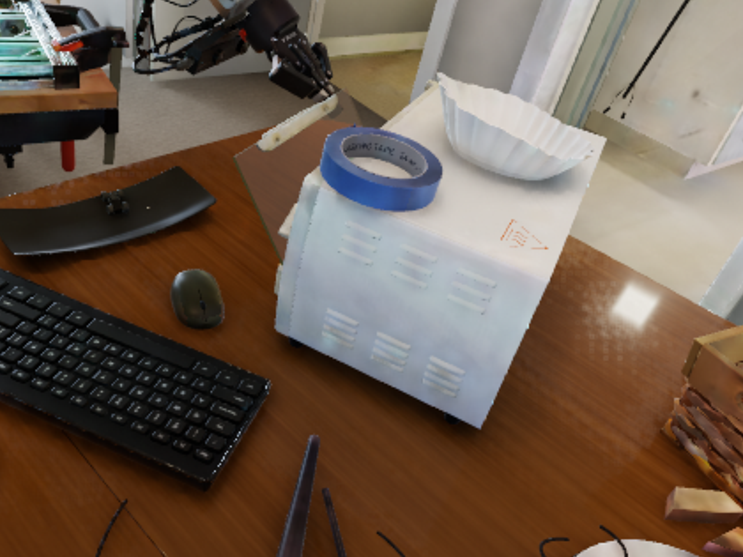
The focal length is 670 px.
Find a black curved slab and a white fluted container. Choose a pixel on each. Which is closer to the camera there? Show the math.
Black curved slab: at (89, 223), depth: about 83.4 cm
White fluted container: at (533, 151), depth: about 61.7 cm
Depths: 61.7 < 83.4
Closer: white fluted container
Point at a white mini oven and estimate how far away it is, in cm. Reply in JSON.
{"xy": [411, 283], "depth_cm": 58.9}
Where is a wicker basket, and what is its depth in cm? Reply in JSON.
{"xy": [713, 377], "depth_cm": 61.6}
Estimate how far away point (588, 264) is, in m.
0.948
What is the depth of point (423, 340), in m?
0.608
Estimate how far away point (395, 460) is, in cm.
61.9
